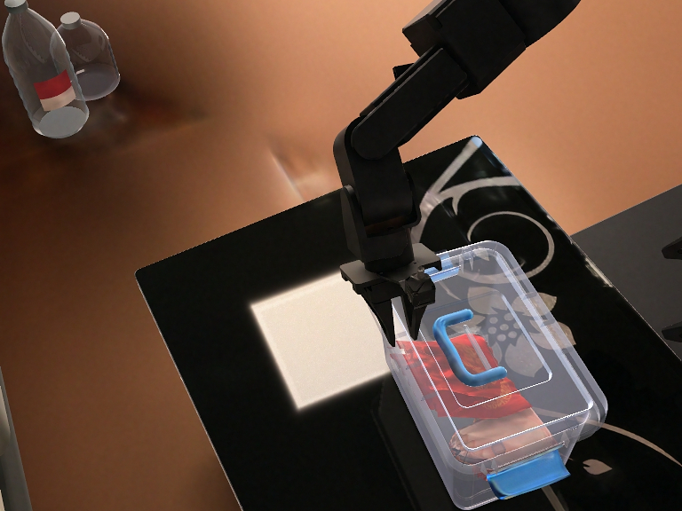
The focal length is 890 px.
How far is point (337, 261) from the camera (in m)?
1.32
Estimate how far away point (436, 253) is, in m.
1.16
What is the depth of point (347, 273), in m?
0.99
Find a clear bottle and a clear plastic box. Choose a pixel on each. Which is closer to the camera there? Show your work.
Clear bottle: pixel (61, 92), depth ≈ 205.5 cm
Clear plastic box: pixel (520, 475), depth ≈ 98.6 cm
Compare the depths: 98.6 < 205.5
Closer to the camera: clear plastic box
